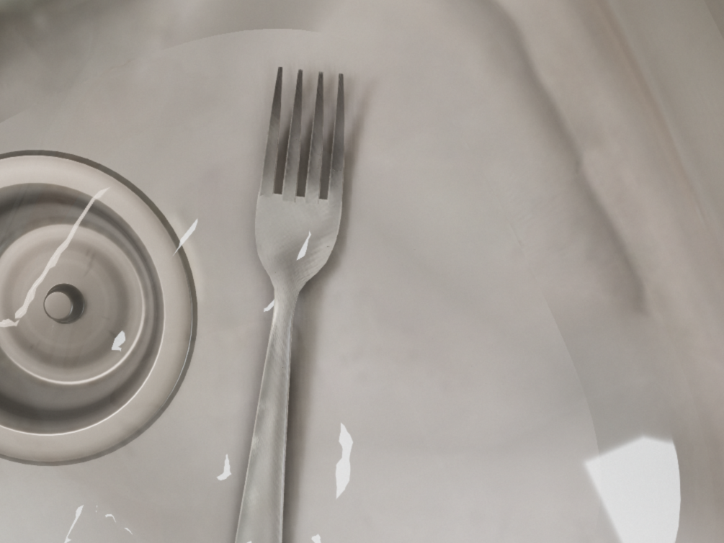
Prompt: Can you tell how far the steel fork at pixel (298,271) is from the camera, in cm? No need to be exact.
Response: 24 cm

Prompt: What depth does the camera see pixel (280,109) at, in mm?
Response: 231 mm

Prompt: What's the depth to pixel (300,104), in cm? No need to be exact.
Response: 23 cm

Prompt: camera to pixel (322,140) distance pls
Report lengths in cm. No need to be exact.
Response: 23 cm

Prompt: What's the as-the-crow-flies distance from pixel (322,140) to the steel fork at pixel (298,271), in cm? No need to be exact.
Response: 4 cm

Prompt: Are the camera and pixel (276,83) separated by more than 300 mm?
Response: no

